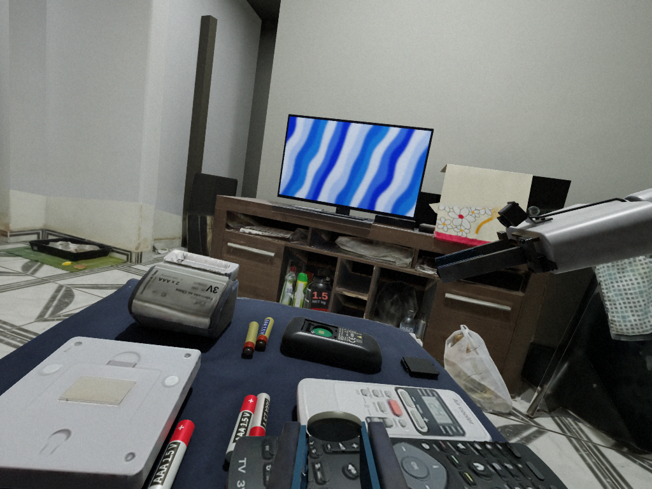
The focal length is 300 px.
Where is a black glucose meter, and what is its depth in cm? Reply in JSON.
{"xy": [330, 342], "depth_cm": 27.2}
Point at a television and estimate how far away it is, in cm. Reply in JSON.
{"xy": [374, 181], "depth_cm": 146.1}
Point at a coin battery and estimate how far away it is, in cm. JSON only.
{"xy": [335, 431], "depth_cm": 10.5}
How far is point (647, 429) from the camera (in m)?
1.101
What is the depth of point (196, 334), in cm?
26.9
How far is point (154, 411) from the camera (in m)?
0.160
